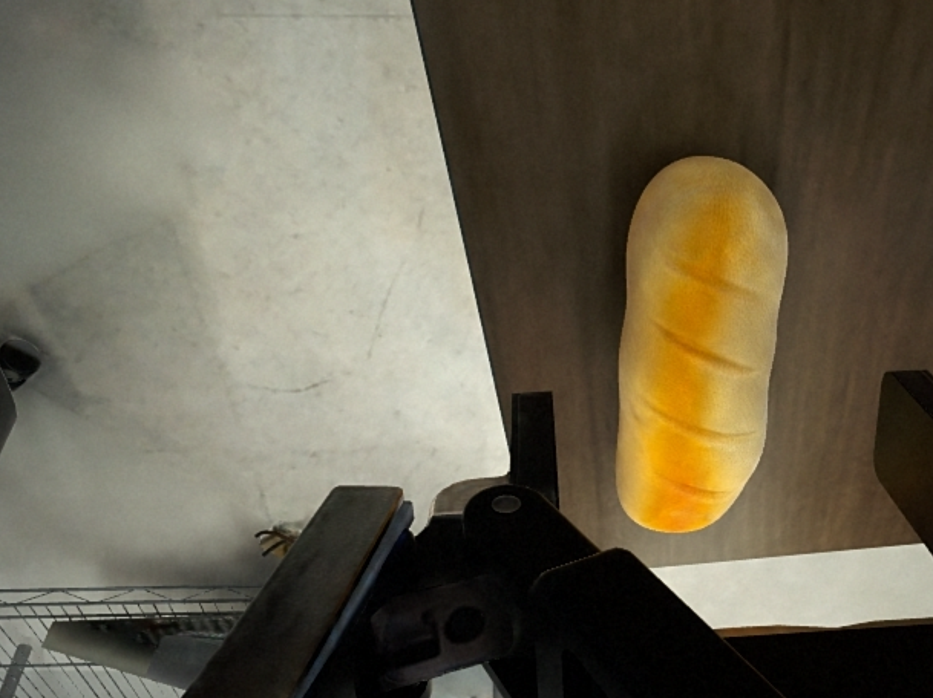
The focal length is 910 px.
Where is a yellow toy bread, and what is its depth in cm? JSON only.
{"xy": [730, 267], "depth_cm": 15.7}
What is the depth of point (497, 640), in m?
0.125
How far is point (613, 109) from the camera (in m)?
0.161
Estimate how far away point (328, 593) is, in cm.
10.1
